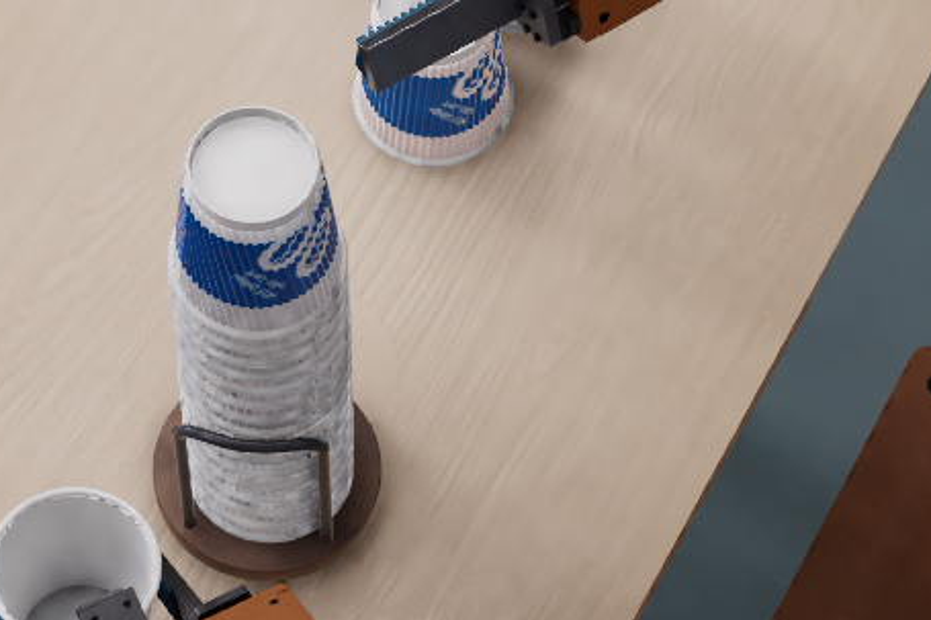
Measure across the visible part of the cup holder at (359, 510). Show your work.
Actual size ≈ 10.6 cm
Edges: (155, 492), (380, 489)
Size in pixels = sqrt((380 - 155)^2 + (492 - 489)^2) = 225 px
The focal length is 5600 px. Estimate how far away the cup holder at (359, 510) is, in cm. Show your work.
Distance from the camera = focal length * actual size / size in pixels = 5600 * 10.6 / 225 = 263.8 cm
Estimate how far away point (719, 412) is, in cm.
269.2
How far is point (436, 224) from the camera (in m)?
2.73
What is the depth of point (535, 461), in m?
2.68
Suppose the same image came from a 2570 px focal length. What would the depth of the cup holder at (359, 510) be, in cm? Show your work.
Distance from the camera = focal length * actual size / size in pixels = 2570 * 10.6 / 225 = 121.1 cm
